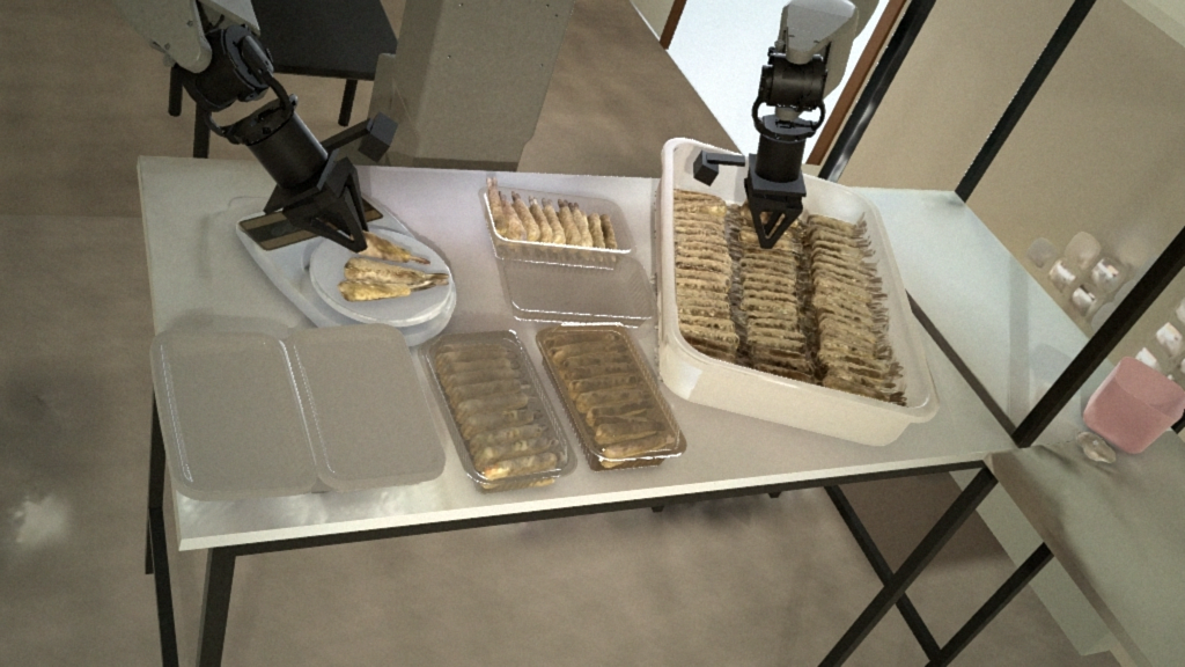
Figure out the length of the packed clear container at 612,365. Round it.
16 cm.
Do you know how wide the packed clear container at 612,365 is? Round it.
10 cm, roughly.
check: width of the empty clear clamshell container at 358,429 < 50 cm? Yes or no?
yes
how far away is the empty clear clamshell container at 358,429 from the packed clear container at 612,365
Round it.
Around 27 cm, point to point.
